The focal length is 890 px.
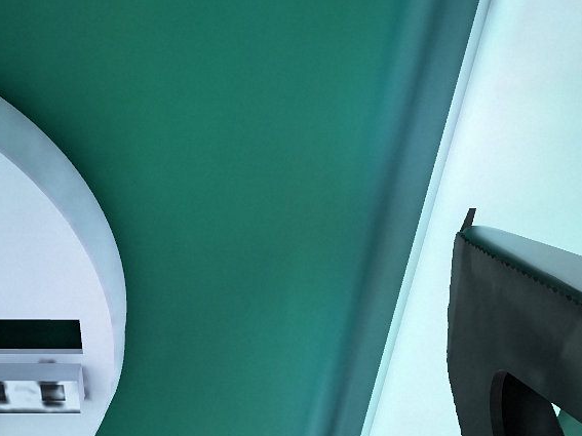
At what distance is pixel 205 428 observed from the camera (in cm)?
19.3

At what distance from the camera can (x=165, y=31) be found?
149 mm

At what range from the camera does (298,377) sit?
187mm

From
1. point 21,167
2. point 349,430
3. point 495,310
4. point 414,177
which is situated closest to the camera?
point 495,310

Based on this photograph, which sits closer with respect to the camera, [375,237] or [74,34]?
[74,34]

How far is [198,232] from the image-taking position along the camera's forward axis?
16.8 centimetres

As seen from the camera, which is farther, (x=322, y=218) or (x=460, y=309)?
(x=322, y=218)

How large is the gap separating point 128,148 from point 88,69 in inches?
0.63

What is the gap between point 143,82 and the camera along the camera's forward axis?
15.3 centimetres

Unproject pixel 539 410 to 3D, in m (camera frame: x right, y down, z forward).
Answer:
(0.024, 0.019, 0.086)

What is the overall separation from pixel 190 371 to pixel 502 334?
0.115 metres

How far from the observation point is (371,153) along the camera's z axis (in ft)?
0.532

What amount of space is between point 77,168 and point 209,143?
25 millimetres

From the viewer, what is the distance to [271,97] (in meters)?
0.156

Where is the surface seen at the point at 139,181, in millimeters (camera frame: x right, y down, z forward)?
(-28, -7, 162)

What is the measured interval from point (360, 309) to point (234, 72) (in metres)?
0.056

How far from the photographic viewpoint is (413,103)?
15.8 centimetres

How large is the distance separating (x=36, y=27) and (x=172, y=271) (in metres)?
0.053

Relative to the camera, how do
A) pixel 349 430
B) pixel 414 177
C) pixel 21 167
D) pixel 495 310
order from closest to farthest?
1. pixel 495 310
2. pixel 21 167
3. pixel 414 177
4. pixel 349 430

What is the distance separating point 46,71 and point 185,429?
0.085 meters

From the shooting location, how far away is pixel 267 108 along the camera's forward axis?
157 millimetres

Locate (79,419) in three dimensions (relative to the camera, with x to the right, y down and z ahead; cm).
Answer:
(-4.1, 3.9, 16.9)

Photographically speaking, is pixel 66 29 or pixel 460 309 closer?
pixel 460 309
